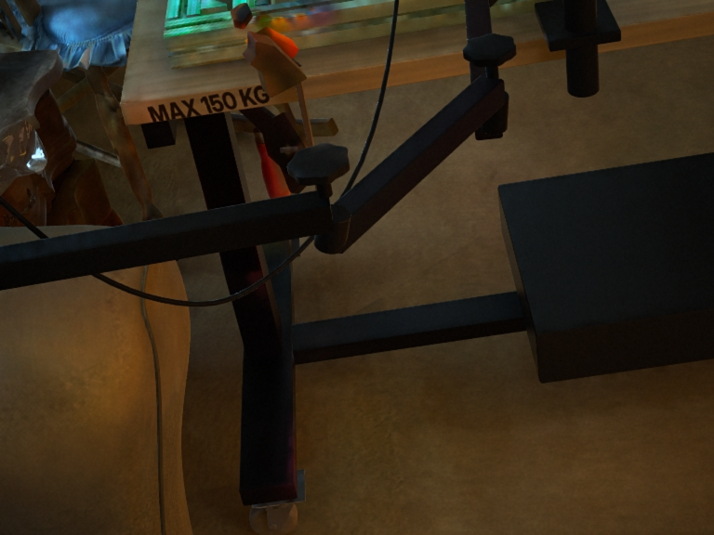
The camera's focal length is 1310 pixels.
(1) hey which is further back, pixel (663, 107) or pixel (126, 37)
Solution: Probably pixel (663, 107).
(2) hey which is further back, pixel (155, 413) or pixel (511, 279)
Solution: Probably pixel (511, 279).
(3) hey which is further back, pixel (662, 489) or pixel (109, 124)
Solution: Probably pixel (109, 124).
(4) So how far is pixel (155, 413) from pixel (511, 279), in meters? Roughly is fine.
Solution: Straight line: 1.1 metres.
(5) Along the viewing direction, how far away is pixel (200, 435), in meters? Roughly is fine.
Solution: Its depth is about 1.9 metres.
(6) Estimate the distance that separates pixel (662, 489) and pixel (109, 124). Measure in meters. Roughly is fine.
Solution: roughly 1.1 metres
